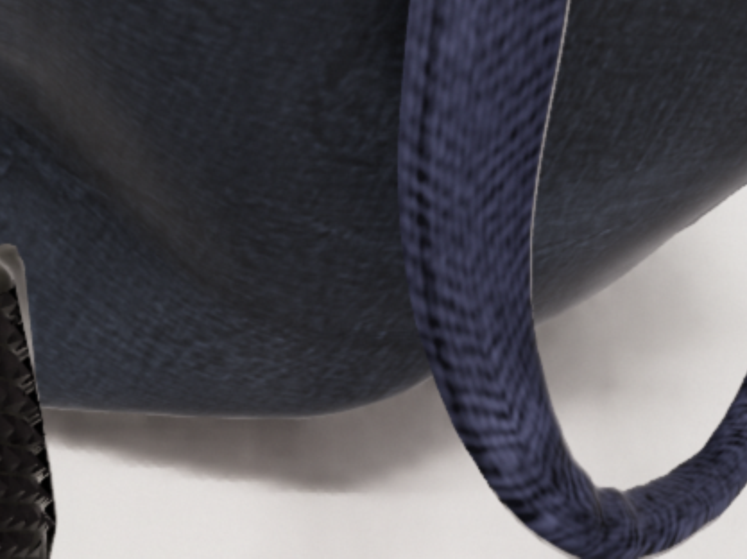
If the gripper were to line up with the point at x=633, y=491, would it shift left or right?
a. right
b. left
a.
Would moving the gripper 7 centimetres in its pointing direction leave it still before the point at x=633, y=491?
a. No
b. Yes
a.
